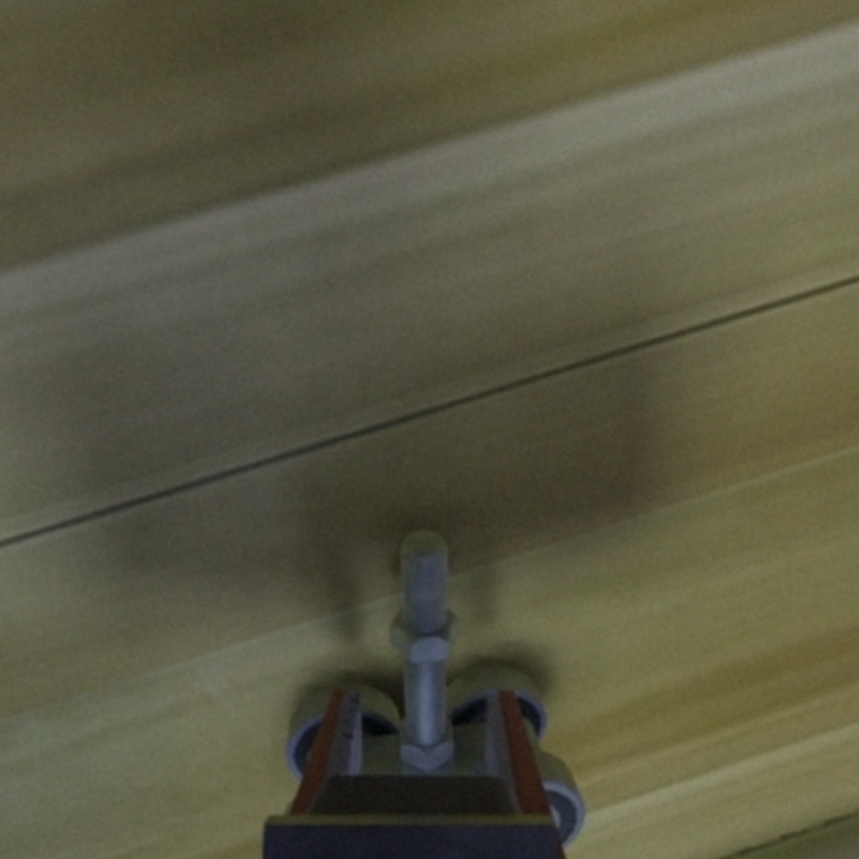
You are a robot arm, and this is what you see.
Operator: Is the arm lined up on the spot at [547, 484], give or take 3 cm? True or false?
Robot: False.
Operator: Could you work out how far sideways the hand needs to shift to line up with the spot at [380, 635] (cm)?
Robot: Left: 1.3 cm.
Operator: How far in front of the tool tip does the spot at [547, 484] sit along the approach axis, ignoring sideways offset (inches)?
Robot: Approx. 1.2 in.
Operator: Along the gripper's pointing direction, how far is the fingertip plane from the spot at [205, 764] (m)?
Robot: Approx. 0.030 m.
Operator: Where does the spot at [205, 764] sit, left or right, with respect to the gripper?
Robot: Left.
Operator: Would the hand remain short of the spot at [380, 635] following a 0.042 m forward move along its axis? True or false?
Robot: False.
